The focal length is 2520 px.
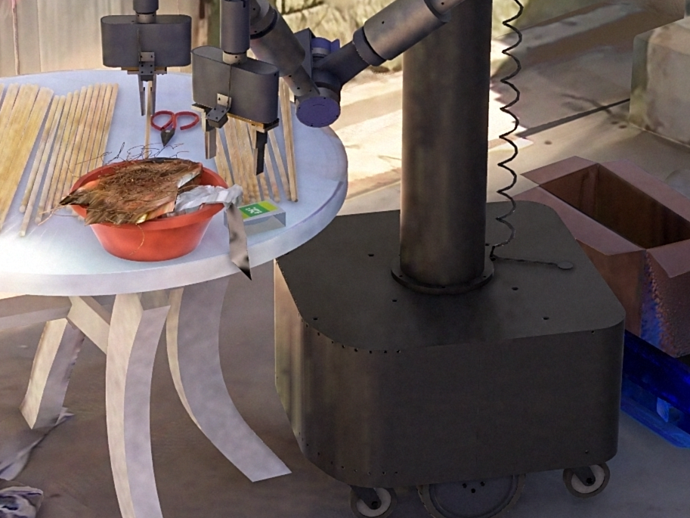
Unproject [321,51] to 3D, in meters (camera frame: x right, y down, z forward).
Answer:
(-0.039, -0.343, 4.182)

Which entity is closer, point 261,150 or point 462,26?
point 261,150

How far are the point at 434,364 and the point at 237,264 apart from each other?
1.751 feet

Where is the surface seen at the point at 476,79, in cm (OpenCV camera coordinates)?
(23.4, -31.9, 450.1)

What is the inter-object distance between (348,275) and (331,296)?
9.1cm

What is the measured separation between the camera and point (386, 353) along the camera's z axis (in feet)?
14.605

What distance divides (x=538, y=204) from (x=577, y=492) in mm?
608

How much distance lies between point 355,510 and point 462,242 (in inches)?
20.95

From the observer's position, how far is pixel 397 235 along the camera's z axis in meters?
4.876

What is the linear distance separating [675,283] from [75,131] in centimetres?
131.6

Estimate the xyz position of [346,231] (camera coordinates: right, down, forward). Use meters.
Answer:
(0.003, -0.054, 4.894)

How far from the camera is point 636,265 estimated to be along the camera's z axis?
507.4 cm

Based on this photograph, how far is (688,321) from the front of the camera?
16.961 feet

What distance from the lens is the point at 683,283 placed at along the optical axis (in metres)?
5.123

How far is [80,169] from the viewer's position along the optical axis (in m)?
4.393

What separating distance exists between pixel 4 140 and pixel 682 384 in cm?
142.9

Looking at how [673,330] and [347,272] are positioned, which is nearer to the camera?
[347,272]

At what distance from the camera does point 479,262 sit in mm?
4677

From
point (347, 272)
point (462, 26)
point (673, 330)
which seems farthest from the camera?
point (673, 330)

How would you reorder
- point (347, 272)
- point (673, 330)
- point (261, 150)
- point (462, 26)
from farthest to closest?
1. point (673, 330)
2. point (347, 272)
3. point (462, 26)
4. point (261, 150)

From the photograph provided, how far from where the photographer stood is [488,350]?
4.488 metres

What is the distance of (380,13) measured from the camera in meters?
4.086
